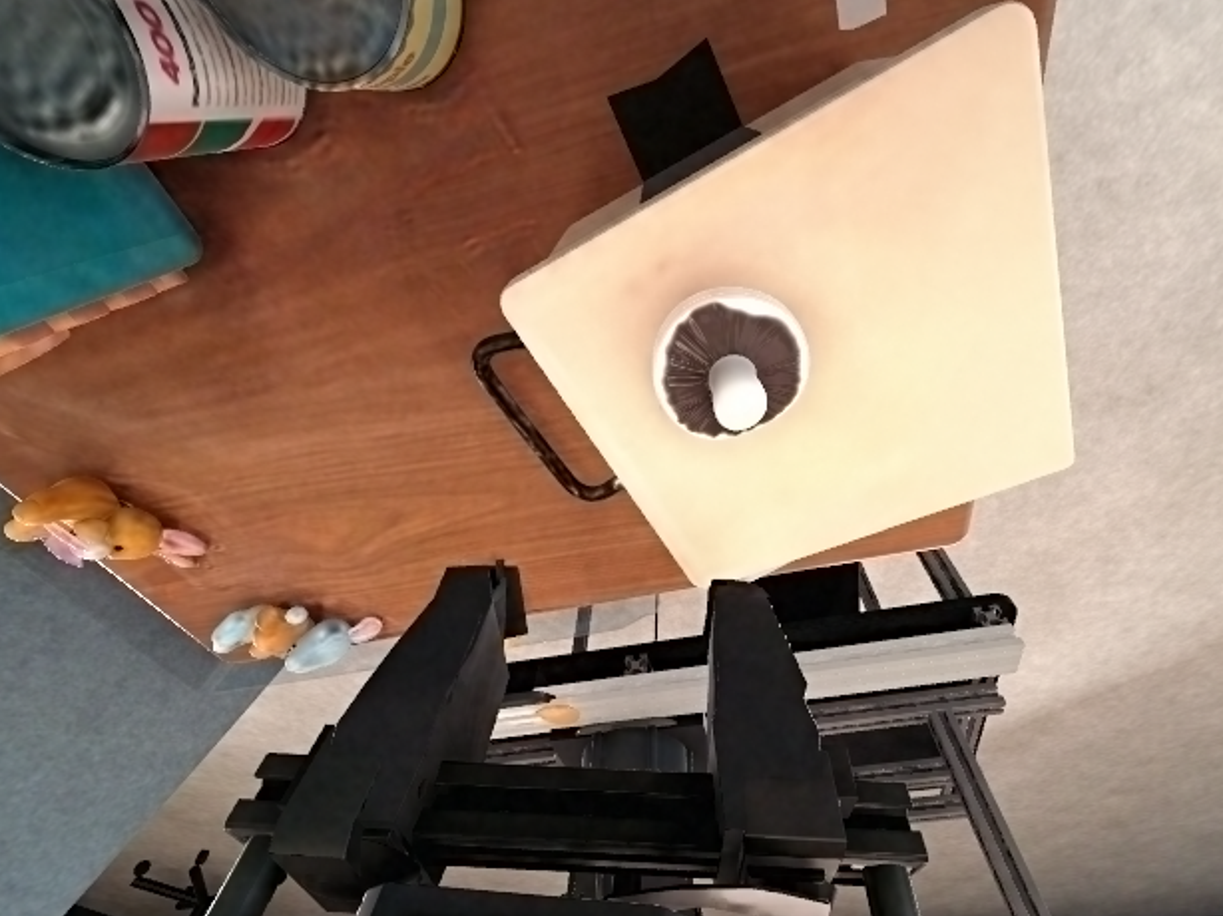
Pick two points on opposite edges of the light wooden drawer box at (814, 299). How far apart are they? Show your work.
Physical span ≈ 16.0 cm
Edge pixels: (519, 337), (1057, 269)
Apparent span = √((1057 - 519)² + (337 - 269)²) = 542 px
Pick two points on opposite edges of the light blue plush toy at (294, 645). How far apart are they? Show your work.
Physical span ≈ 4.3 cm
Edge pixels: (291, 671), (300, 607)
Apparent span = √((300 - 291)² + (671 - 607)²) = 65 px
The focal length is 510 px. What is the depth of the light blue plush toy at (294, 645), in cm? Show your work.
Distance from the camera = focal length · physical span / apparent span = 510 · 4.3 / 65 = 33.7 cm
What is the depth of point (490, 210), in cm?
23.0
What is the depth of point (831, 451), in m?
0.18
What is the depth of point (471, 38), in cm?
19.5
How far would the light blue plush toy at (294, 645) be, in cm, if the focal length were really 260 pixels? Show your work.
Distance from the camera = focal length · physical span / apparent span = 260 · 4.3 / 65 = 17.2 cm
